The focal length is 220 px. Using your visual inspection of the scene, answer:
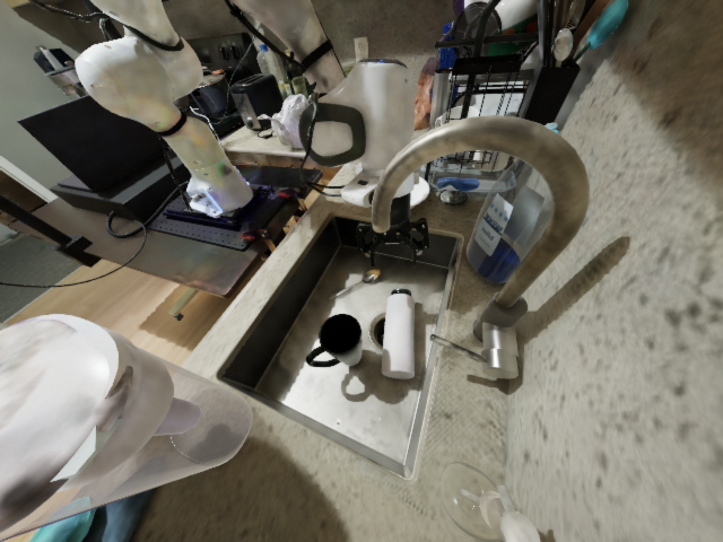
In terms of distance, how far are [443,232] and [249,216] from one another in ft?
2.031

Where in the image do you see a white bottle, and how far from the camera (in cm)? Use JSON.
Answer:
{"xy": [399, 309], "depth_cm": 57.0}

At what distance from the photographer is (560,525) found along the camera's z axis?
7.79 inches

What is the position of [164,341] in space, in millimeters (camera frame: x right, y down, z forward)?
(-1309, 469, 1485)

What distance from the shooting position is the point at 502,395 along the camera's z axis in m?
0.365

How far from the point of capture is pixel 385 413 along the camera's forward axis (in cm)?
49.9

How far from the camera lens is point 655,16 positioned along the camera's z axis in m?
0.248

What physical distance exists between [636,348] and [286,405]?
590mm

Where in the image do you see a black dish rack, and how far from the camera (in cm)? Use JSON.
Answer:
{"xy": [545, 89], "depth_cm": 39.8}

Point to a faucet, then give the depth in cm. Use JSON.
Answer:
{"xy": [504, 130], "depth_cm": 17.6}

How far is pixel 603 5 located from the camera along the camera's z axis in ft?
1.074

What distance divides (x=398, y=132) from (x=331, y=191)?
1.631 ft

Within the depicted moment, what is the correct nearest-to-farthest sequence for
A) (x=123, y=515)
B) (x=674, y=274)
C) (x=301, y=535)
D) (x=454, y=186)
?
(x=674, y=274), (x=301, y=535), (x=123, y=515), (x=454, y=186)

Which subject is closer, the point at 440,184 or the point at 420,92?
the point at 440,184

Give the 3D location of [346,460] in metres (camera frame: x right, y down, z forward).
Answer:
(-0.023, 0.288, 0.340)

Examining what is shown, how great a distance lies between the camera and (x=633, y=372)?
16.9 cm

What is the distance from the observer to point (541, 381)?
0.928 feet

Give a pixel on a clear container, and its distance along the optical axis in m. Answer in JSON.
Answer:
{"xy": [183, 428], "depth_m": 0.237}

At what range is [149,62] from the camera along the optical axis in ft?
1.501

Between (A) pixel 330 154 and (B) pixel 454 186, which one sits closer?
(A) pixel 330 154

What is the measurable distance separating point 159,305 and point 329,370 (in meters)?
1.807
